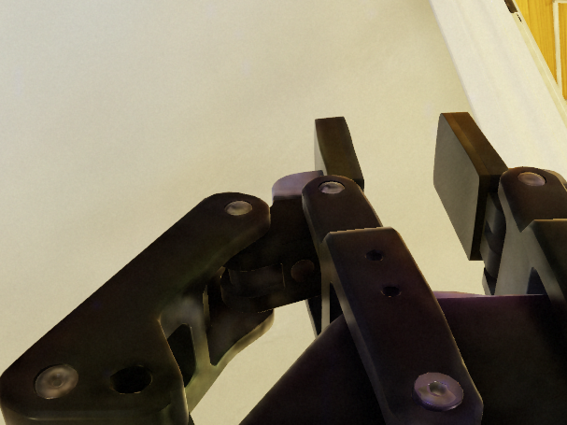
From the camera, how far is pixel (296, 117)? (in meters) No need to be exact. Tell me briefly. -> Pixel (296, 117) lies at roughly 0.66 meters from the camera.
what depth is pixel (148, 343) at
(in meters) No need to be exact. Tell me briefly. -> The camera is separated from pixel (148, 343) by 0.09 meters.
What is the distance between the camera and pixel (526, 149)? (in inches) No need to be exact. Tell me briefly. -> The depth of pixel (526, 149) is 21 inches.
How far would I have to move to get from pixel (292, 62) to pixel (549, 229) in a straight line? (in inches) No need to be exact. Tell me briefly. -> In the real scene, pixel (292, 62) and pixel (549, 229) are separated by 24 inches, point to point.
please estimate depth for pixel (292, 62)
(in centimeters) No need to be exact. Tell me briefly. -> Along the camera's viewing axis, pixel (292, 62) is 69 centimeters out.
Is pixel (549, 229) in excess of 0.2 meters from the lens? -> No.
